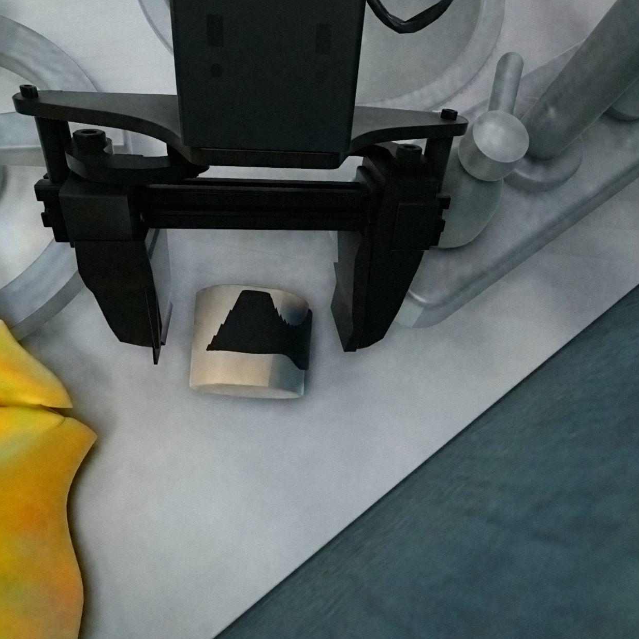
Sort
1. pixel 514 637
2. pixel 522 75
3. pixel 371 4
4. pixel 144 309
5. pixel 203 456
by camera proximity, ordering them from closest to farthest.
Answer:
pixel 514 637
pixel 371 4
pixel 144 309
pixel 203 456
pixel 522 75

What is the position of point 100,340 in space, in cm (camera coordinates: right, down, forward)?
(-7.1, 0.7, 15.6)

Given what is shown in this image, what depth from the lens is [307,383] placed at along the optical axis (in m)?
0.161

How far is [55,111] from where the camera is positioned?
96 mm

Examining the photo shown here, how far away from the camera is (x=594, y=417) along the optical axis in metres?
0.106

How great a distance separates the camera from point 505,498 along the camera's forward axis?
0.099m

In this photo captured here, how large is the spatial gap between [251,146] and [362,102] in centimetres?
12.8

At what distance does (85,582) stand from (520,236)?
0.176m

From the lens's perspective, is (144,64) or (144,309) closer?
(144,309)

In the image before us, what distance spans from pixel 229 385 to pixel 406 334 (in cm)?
7.1

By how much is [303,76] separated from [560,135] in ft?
0.390

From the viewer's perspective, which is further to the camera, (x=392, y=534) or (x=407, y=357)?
(x=407, y=357)

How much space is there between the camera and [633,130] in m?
0.188

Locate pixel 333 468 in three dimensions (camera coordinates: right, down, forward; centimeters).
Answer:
(0.4, 4.8, 15.5)

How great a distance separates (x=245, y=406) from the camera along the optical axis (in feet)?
0.514

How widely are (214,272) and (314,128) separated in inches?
3.80

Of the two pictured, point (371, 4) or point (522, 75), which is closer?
point (371, 4)

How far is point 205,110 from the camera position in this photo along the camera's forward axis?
0.074 meters

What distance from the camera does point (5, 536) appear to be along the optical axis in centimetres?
12.4

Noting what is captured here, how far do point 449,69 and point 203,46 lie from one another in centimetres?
16.0

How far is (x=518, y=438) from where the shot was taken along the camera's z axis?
0.411ft

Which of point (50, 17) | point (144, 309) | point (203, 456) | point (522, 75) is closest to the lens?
point (144, 309)

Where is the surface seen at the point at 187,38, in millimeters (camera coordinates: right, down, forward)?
(-19, -40, 69)
